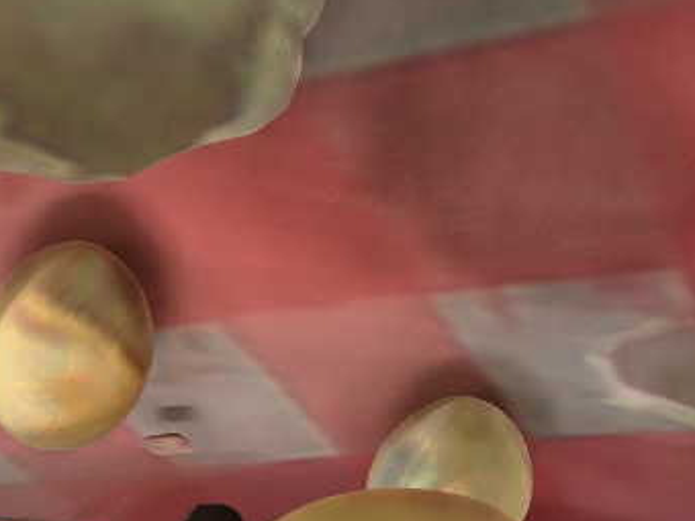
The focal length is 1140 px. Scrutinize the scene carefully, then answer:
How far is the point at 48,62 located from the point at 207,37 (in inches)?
0.41

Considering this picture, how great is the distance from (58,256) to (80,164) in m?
0.05

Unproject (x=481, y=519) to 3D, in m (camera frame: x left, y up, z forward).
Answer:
(-0.012, -0.022, 0.099)

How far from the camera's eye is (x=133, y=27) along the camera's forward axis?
7.1 cm

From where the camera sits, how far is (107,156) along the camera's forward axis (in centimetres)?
8.0

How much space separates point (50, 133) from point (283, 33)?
0.02m

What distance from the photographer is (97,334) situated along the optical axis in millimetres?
130

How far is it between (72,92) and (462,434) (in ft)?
0.27

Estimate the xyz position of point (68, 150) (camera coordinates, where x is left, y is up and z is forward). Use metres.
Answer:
(0.019, 0.008, 0.078)

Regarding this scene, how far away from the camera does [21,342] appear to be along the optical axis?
13.0cm

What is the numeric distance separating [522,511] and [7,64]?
0.344 ft

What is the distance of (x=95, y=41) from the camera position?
0.07m

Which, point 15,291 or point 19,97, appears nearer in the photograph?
point 19,97

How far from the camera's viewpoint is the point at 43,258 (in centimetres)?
12.7

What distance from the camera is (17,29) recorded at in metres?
0.07

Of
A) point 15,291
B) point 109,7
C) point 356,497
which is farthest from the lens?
point 15,291

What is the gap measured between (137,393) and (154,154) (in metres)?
0.07

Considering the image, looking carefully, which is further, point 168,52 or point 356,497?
point 356,497

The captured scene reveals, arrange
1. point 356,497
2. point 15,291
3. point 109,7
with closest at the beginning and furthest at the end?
point 109,7, point 356,497, point 15,291

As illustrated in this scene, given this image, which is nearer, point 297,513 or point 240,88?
point 240,88

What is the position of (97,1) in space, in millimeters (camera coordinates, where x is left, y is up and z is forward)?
(15, 16, 69)

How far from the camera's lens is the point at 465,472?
14.3 centimetres

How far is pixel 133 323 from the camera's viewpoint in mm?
132
